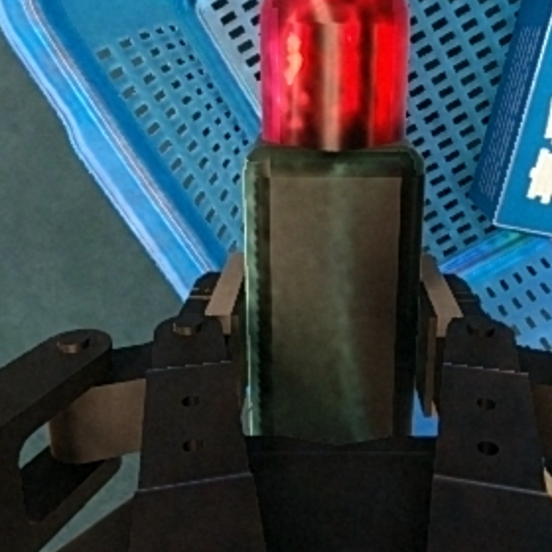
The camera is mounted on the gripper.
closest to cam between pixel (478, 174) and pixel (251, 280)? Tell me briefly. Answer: Depth-wise, of pixel (478, 174) and pixel (251, 280), the nearer is pixel (251, 280).
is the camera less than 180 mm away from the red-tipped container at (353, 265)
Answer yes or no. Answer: Yes.
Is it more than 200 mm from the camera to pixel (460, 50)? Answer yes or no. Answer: Yes.
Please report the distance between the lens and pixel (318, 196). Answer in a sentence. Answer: From where the picture was taken, pixel (318, 196) is about 116 mm away.
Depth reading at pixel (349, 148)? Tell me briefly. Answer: The picture puts pixel (349, 148) at a depth of 115 mm.
